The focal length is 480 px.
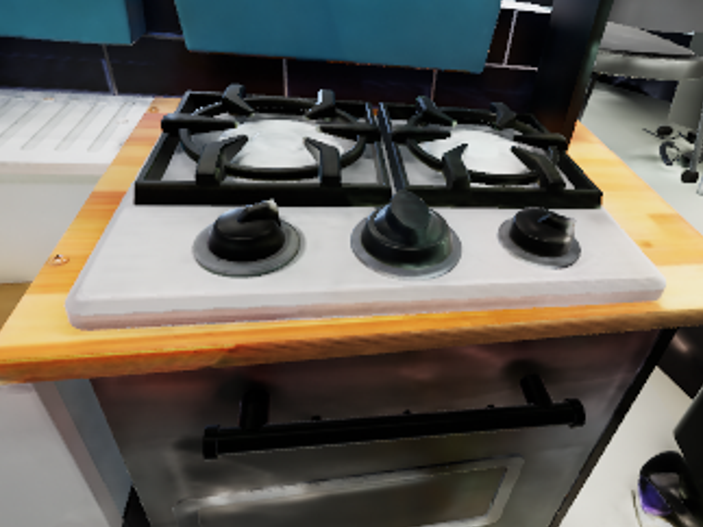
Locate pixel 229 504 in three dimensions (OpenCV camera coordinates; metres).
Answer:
(-0.073, 0.159, 0.349)

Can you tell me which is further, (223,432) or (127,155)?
(127,155)

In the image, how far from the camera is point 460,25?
1.200 ft

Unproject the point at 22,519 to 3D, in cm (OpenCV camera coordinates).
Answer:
(-16.2, 13.1, 29.5)

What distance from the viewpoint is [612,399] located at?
318 millimetres

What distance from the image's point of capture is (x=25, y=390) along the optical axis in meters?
0.234

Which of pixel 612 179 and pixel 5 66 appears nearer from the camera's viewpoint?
pixel 612 179

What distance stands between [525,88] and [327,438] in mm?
364

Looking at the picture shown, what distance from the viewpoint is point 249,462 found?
32.0 cm

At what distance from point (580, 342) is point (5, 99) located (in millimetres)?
449

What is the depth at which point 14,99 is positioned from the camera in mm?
418

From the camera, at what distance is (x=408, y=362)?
0.898 feet

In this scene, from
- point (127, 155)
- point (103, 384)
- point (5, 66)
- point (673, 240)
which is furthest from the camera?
point (5, 66)

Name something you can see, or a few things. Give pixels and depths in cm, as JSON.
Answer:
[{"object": "stove knob", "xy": [249, 227], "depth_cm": 24.0}]

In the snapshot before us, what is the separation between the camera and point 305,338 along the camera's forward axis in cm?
22.5

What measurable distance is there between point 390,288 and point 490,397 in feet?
0.413

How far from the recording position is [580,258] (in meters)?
0.252

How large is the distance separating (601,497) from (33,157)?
82.5 centimetres
